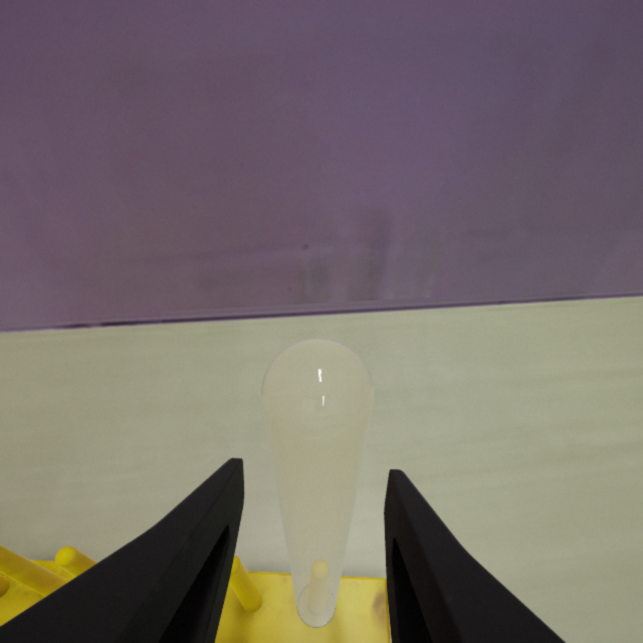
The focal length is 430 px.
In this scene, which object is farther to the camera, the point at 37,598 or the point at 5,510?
the point at 5,510

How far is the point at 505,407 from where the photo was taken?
31.5 cm

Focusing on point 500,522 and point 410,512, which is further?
point 500,522

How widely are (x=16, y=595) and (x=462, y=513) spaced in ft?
0.808

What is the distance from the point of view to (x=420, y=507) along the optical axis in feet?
0.272

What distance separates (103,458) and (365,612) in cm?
18.8

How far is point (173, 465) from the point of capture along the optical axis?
281 mm

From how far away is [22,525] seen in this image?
25.4cm

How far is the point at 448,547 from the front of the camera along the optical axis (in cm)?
7.0

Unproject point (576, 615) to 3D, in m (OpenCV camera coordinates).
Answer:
(0.135, 0.156, 0.228)

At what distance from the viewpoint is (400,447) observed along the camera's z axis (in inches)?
11.49

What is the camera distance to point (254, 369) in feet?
1.099

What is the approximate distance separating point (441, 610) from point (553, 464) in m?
0.271

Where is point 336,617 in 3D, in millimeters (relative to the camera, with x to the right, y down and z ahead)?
(7, 147, 213)

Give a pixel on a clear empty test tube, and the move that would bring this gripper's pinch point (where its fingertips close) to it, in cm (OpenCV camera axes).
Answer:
[320,454], offset (0.2, -1.9, -3.7)

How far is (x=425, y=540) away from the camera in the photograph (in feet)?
0.235

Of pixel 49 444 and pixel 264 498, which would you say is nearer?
pixel 264 498

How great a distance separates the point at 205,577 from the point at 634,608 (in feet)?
0.852
